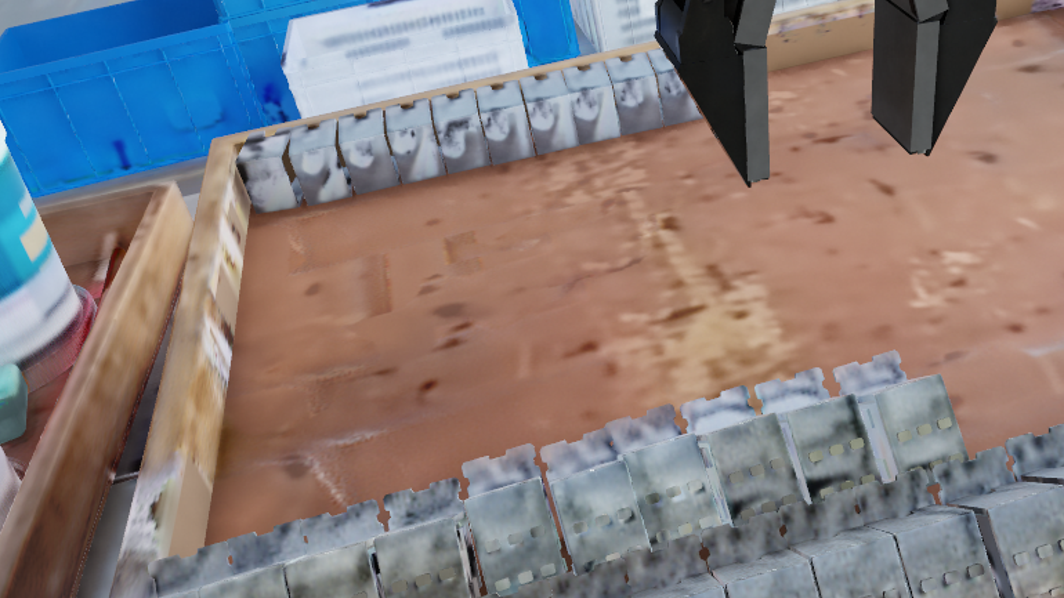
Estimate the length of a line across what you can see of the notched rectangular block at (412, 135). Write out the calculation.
Actual size ~ 3.7 cm
Edge pixels: (405, 109), (424, 179)
Apparent size = sqrt((424 - 405)**2 + (179 - 109)**2) = 73 px
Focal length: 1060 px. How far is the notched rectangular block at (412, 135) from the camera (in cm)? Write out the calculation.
Depth = focal length * actual size / apparent size = 1060 * 3.7 / 73 = 53.7 cm
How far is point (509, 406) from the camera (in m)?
0.399
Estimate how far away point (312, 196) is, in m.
0.536
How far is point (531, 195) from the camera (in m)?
0.523
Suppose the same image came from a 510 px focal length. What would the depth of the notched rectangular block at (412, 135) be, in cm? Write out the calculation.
Depth = focal length * actual size / apparent size = 510 * 3.7 / 73 = 25.8 cm
